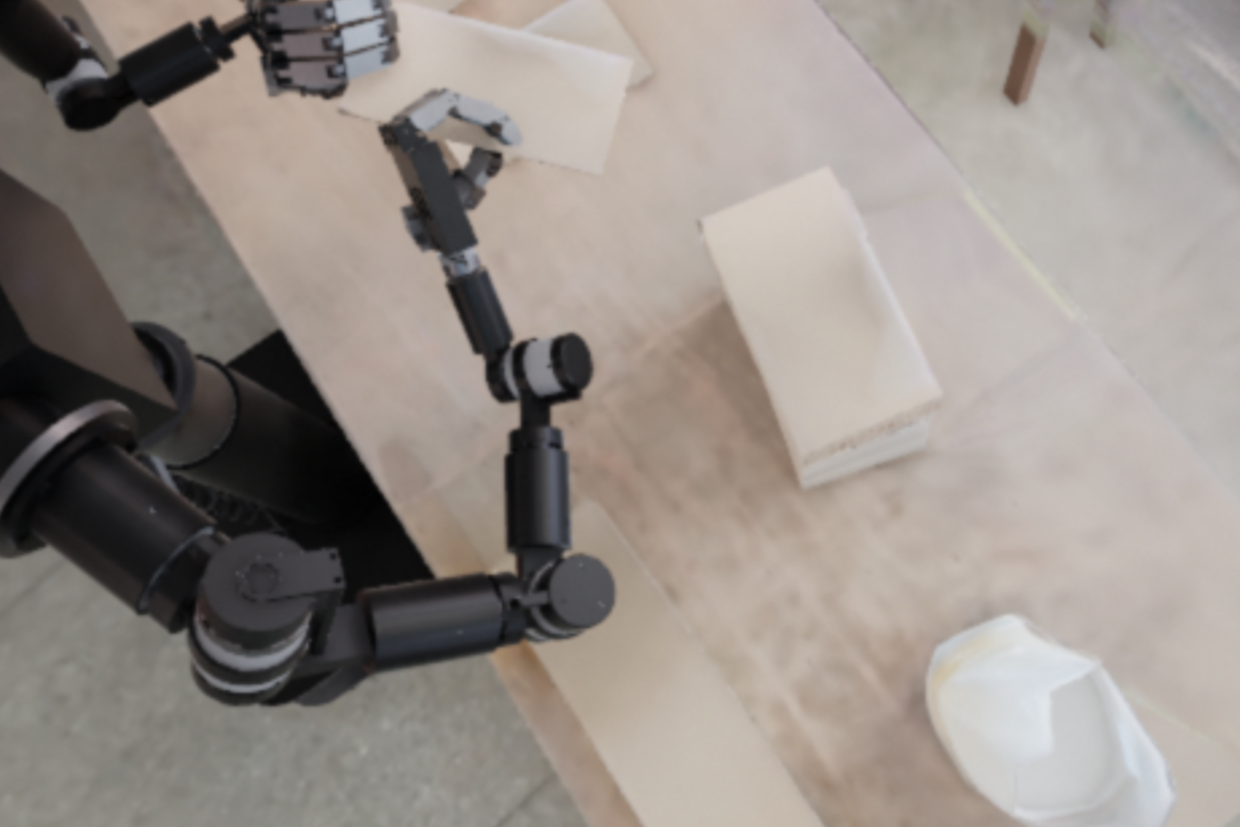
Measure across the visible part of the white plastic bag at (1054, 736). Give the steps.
True span ≈ 19.7 cm
Edge pixels: (975, 789), (1121, 693)
Span in the image = √((1121 - 975)² + (789 - 693)²) = 175 px
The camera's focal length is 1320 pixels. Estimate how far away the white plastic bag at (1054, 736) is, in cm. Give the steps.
Distance from the camera = focal length · true span / span in the image = 1320 · 19.7 / 175 = 148.6 cm
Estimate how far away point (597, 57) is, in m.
1.604
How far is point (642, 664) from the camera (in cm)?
167.8
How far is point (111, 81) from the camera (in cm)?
170.5
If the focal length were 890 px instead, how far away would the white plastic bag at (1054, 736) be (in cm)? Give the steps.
Distance from the camera = focal length · true span / span in the image = 890 · 19.7 / 175 = 100.2 cm
